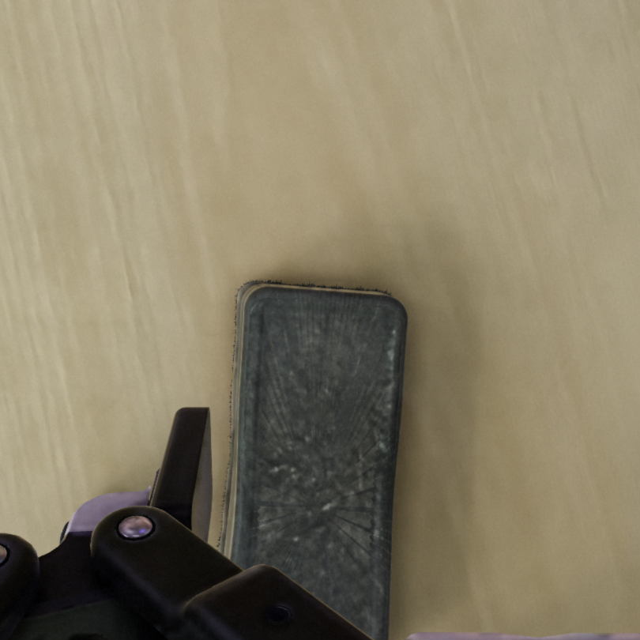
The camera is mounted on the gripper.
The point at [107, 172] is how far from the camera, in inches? I'd estimate 9.9 in.
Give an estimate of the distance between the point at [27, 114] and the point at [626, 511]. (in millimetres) Roughly 235 mm.
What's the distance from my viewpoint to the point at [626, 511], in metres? That's 0.274 m.
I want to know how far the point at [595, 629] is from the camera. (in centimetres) About 27.5 cm.
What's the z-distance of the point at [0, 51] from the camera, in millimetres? I'd estimate 247 mm.
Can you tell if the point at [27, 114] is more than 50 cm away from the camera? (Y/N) N.
